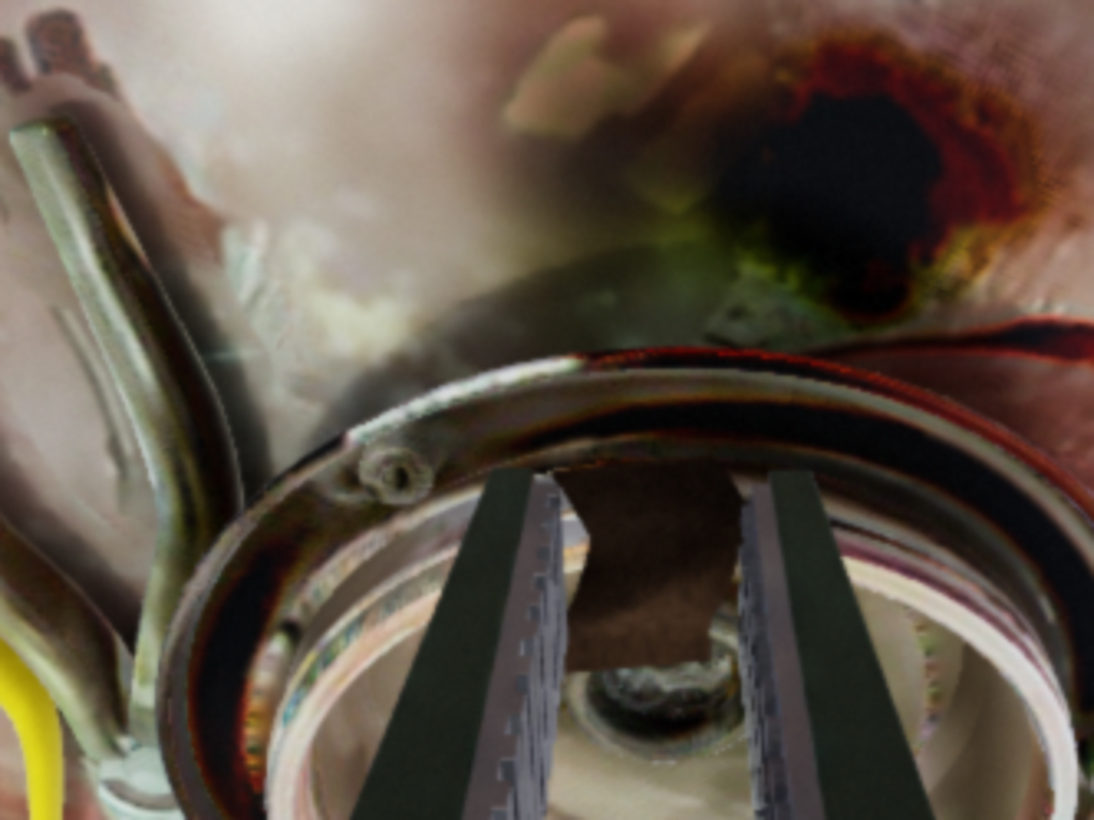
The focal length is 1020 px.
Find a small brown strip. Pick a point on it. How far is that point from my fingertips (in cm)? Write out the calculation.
Where the fingertips would meet: pixel (651, 575), depth ~ 11.2 cm
Small brown strip: pixel (657, 610), depth ~ 11.6 cm
Ahead = object depth - fingertip depth = 11.6 - 11.2 = 0.4 cm
Right of the fingertips ~ 0.1 cm
Down from the fingertips ~ 0.5 cm
Straight-line distance = sqrt(ahead**2 + right**2 + down**2) = sqrt(0.4**2 + 0.1**2 + 0.5**2) = 0.6 cm
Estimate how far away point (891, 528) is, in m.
0.164
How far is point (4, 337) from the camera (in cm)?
18.4
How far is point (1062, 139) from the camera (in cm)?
17.1
